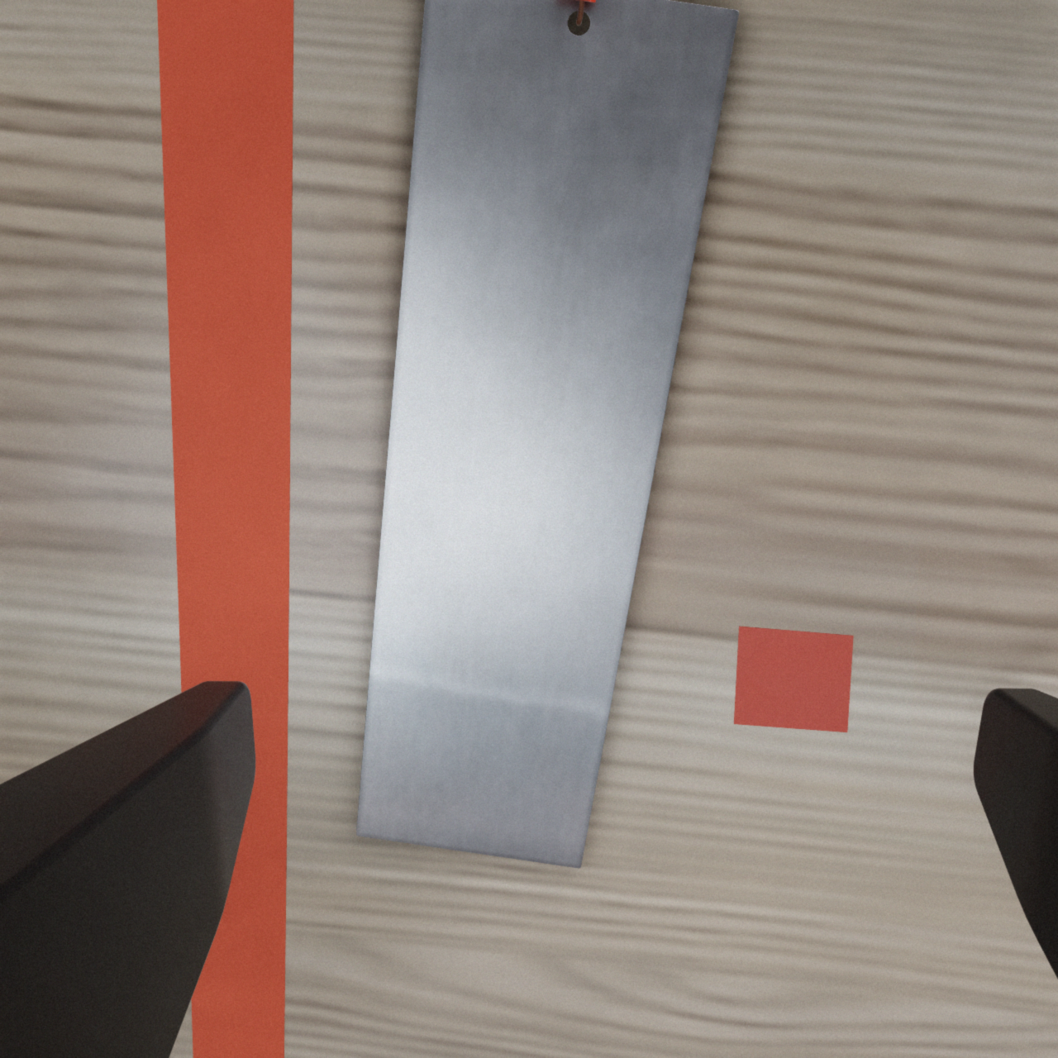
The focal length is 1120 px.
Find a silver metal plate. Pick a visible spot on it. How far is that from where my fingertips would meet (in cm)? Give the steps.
Where the fingertips would meet: at (616, 737), depth: about 10.9 cm
Silver metal plate: at (518, 569), depth: about 19.1 cm
Ahead = object depth - fingertip depth = 19.1 - 10.9 = 8.2 cm
Right of the fingertips: about -1.0 cm
Down from the fingertips: about -1.3 cm
Straight-line distance = sqrt(ahead^2 + right^2 + down^2) = sqrt(8.2^2 + (-1.0)^2 + (-1.3)^2) = 8.4 cm
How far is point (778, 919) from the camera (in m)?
0.219
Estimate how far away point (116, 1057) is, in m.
0.078
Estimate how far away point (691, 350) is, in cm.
17.8
